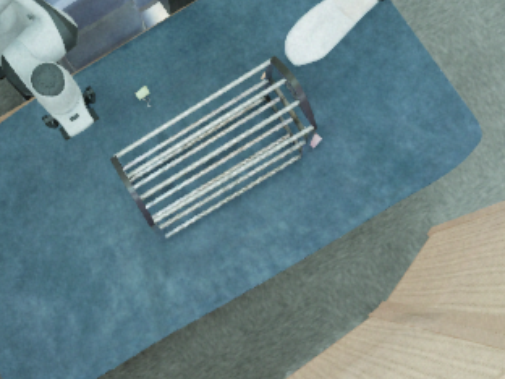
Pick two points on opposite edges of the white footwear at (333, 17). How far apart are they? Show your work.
Real size ≈ 9.4 cm
Edge pixels: (319, 3), (347, 31)
Size in the image = √((347 - 319)² + (31 - 3)²) = 40 px
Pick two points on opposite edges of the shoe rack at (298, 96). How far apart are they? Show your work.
Real size ≈ 42.2 cm
Edge pixels: (134, 202), (305, 96)
Size in the image = √((305 - 134)² + (202 - 96)²) = 201 px
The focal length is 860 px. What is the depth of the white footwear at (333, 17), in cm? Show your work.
Depth = focal length × real size / size in the image = 860 × 9.4 / 40 = 202.1 cm
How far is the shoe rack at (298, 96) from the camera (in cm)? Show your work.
Depth = focal length × real size / size in the image = 860 × 42.2 / 201 = 180.6 cm
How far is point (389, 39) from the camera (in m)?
2.209
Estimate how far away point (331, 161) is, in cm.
219.5
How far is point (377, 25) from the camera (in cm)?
221.6
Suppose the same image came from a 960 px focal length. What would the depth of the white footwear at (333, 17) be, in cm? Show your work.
Depth = focal length × real size / size in the image = 960 × 9.4 / 40 = 225.6 cm
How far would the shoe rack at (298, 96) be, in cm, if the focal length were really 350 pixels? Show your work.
Depth = focal length × real size / size in the image = 350 × 42.2 / 201 = 73.5 cm
